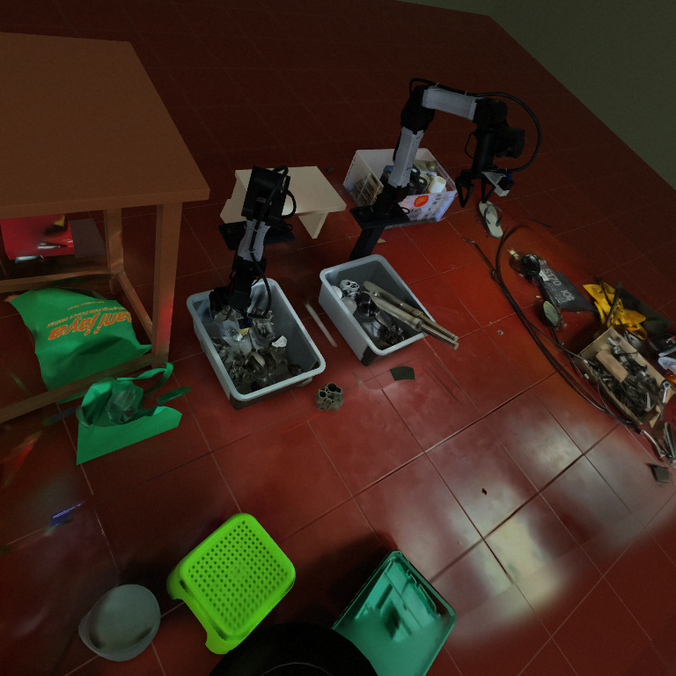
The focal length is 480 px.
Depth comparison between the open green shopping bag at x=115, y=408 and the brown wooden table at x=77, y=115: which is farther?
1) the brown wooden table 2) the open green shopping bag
2
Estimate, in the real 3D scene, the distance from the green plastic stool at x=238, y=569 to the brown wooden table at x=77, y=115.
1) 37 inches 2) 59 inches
1
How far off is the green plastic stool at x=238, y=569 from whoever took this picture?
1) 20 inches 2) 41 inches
2
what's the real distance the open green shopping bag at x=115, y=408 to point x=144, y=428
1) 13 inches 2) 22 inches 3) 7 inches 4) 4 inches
4
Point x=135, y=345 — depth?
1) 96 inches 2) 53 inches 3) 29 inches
2
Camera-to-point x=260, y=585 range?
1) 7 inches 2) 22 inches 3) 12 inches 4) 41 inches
4
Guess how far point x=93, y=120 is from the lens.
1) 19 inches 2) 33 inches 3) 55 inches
2
